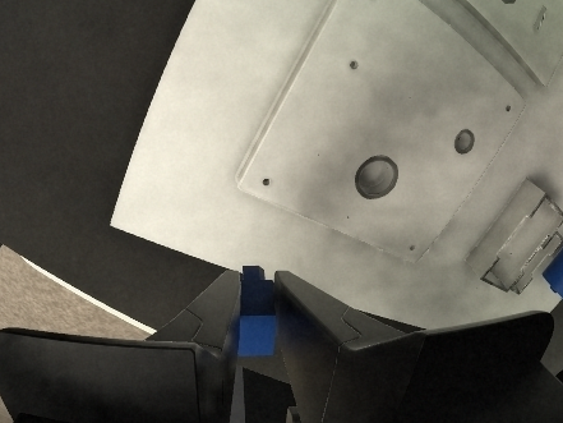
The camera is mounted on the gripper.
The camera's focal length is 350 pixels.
Give me the range from the camera to the surface at (90, 272). About 18.1 cm
The surface at (55, 100): less than 6 cm from camera? (Y/N) N
The surface at (106, 129): less than 6.1 cm from camera? (Y/N) N
